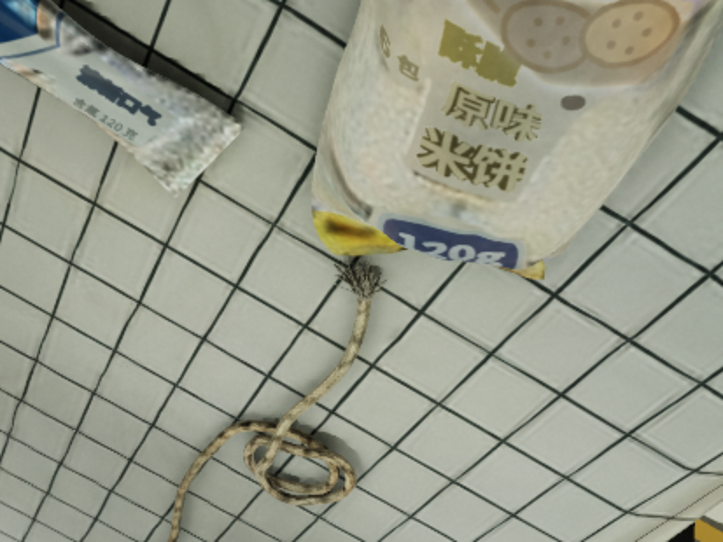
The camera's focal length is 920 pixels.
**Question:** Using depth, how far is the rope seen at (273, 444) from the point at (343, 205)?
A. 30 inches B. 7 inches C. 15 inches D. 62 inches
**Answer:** B.

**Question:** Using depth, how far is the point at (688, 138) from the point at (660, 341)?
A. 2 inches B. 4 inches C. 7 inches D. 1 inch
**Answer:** B.

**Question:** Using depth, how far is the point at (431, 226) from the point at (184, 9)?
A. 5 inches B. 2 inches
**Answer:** A.

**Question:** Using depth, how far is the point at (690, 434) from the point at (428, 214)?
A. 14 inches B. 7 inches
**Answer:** B.

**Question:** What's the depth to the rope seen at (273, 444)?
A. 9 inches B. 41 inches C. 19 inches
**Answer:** C.

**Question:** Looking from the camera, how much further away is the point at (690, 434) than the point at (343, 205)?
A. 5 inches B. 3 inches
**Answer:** B.

